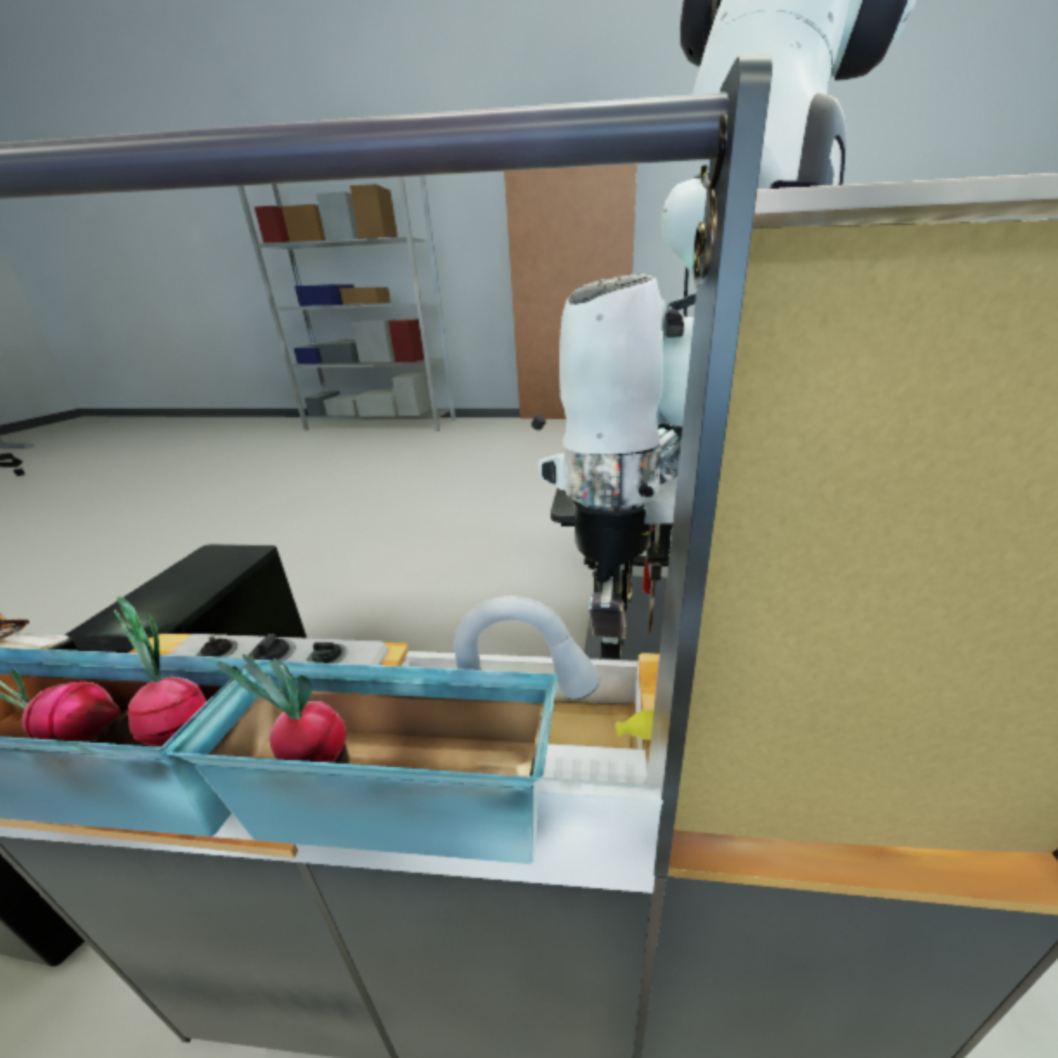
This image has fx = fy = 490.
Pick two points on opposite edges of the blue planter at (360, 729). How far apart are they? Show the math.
Physical size ≈ 14.2 cm
Endpoints: (350, 848), (366, 664)
Size in the image = √((366 − 350)² + (848 − 664)²) = 185 px
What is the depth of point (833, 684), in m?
0.346
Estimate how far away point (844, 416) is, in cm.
26.2
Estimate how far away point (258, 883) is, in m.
0.506
